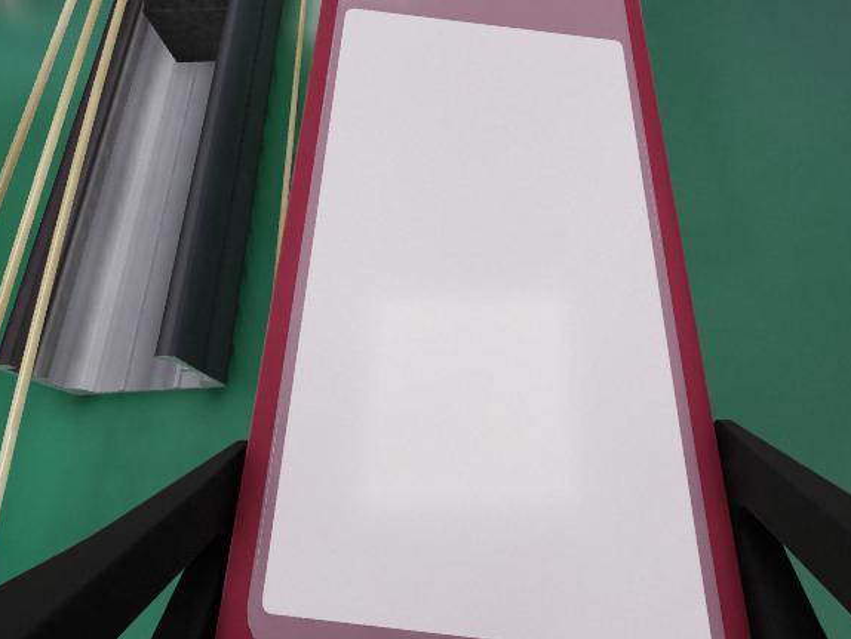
How far would my fingertips travel in a straight line to get to the thin yellow rods at [22, 390]? Answer: 145 mm
